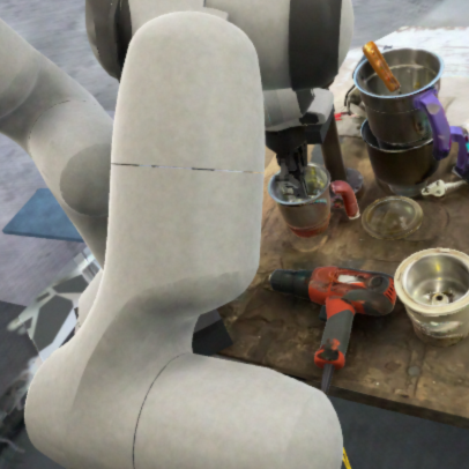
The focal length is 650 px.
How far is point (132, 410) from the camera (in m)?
0.45
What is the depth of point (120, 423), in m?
0.45
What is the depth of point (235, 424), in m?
0.42
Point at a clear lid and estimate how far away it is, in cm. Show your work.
Pixel: (397, 221)
Edges: (361, 218), (422, 218)
Size in pixels = 422 − 361 = 61 px
Physical size ≈ 10.9 cm
Depth = focal length × physical size / size in pixels = 650 × 10.9 / 61 = 116.1 cm
